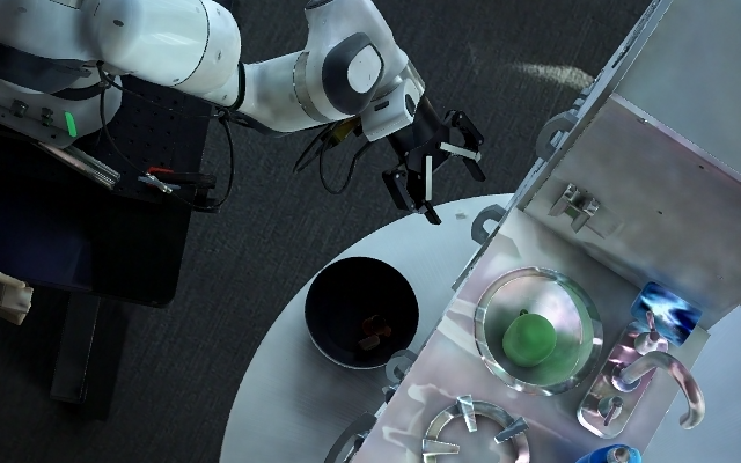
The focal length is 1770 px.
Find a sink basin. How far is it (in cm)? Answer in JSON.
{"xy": [514, 289], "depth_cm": 227.1}
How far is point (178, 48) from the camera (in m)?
1.948
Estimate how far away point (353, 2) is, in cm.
220.1
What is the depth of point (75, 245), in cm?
258.2
